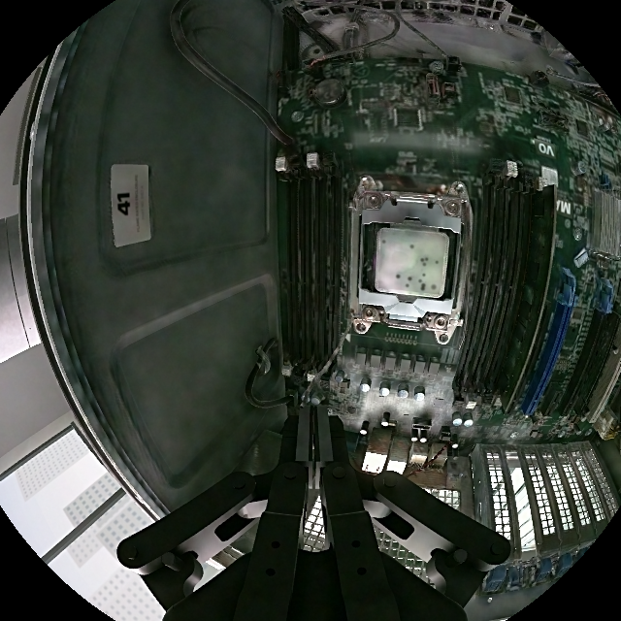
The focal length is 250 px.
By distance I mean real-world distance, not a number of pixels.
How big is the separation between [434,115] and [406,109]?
1.8 centimetres

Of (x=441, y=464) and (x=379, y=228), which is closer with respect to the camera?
(x=379, y=228)

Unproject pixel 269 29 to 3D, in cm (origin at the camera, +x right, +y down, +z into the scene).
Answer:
(-3.2, -21.6, 10.5)

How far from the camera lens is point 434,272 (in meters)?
0.133

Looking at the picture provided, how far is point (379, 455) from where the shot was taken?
164 millimetres

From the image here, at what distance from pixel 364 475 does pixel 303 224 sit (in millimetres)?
143

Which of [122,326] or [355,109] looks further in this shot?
[355,109]

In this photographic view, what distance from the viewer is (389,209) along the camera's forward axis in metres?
0.133

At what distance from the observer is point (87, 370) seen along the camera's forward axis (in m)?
0.060

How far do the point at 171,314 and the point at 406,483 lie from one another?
0.115 m

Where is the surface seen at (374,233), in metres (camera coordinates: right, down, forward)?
(0.038, -0.047, 0.145)

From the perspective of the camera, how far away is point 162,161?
0.079 metres

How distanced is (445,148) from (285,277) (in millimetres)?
138

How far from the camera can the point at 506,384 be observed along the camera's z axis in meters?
0.122

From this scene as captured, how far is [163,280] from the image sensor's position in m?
0.091

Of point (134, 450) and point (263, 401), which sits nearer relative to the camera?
point (134, 450)

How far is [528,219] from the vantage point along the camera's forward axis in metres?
0.103
